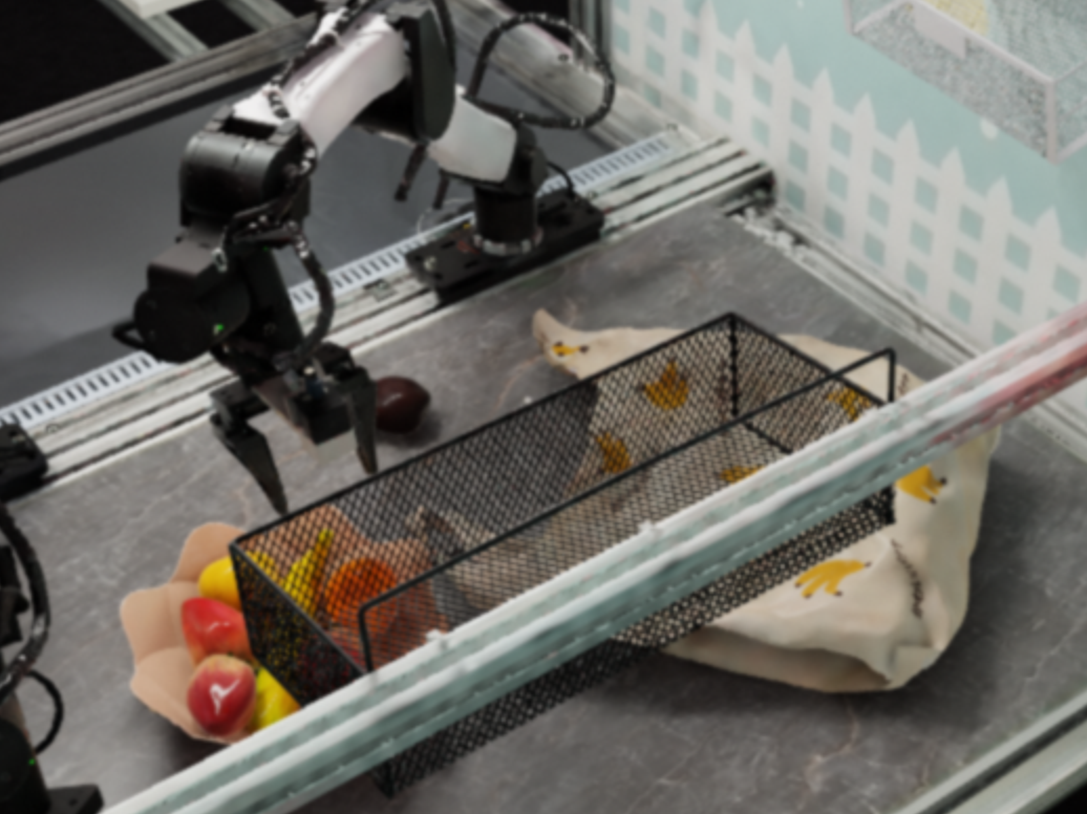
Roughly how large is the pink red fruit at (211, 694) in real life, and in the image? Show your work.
Actual size ≈ 5.2 cm
Edges: (186, 694), (256, 694)
Apparent size = 256 - 186 = 70 px
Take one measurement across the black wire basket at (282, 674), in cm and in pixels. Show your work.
Actual size ≈ 38.0 cm
Edges: (248, 633), (820, 363)
Apparent size = sqrt((820 - 248)^2 + (633 - 363)^2) = 633 px
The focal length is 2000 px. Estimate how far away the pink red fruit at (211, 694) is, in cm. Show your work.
Distance = focal length * actual size / apparent size = 2000 * 5.2 / 70 = 148.6 cm
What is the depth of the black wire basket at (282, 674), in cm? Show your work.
Distance = focal length * actual size / apparent size = 2000 * 38.0 / 633 = 120.1 cm
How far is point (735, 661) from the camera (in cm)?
156.5
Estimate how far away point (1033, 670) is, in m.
1.564
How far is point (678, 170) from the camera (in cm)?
210.3
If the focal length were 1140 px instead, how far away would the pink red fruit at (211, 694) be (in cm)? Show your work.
Distance = focal length * actual size / apparent size = 1140 * 5.2 / 70 = 84.7 cm
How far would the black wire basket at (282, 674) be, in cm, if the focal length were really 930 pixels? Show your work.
Distance = focal length * actual size / apparent size = 930 * 38.0 / 633 = 55.8 cm
